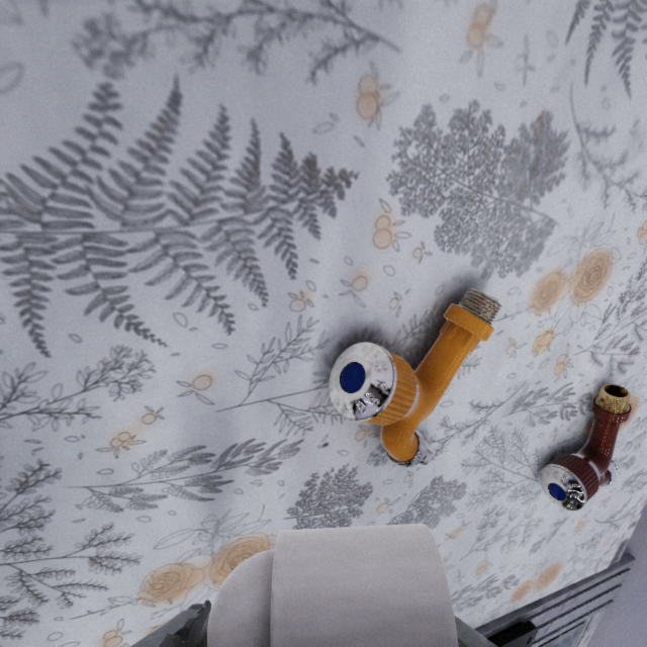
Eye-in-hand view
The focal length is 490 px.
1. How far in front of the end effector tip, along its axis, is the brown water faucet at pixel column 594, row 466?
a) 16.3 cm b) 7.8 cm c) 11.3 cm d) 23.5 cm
d
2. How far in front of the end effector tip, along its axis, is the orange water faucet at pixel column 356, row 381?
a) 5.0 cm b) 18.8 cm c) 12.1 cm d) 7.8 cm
c
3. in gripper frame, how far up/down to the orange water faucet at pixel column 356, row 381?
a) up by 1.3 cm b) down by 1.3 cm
b
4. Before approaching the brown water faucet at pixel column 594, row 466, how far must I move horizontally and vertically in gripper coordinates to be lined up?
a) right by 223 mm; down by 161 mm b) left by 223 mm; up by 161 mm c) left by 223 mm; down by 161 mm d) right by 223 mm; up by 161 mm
a
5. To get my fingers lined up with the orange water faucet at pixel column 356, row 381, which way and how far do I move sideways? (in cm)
Right by 1.8 cm
